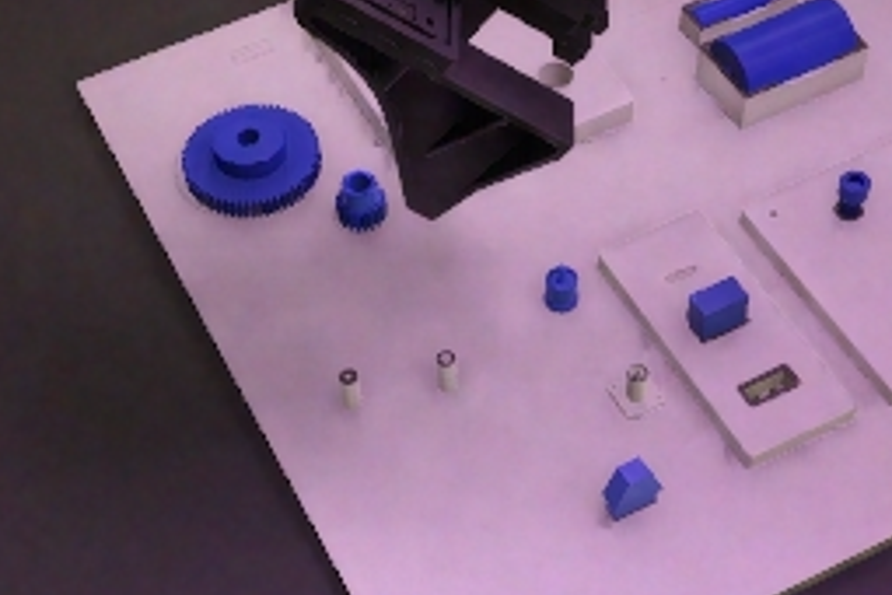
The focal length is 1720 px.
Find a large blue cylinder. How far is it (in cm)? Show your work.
Position in the image: (827, 36)
Edge pixels: (727, 71), (849, 19)
Size in pixels = √((849 − 727)² + (71 − 19)²) = 133 px
Physical size ≈ 6.0 cm
Distance from the camera = focal length × physical size ÷ size in pixels = 1720 × 6.0 ÷ 133 = 77.6 cm
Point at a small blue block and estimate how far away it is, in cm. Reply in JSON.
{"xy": [624, 488], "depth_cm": 64.3}
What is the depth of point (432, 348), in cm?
71.5
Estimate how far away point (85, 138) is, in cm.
80.9
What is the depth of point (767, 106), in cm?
77.2
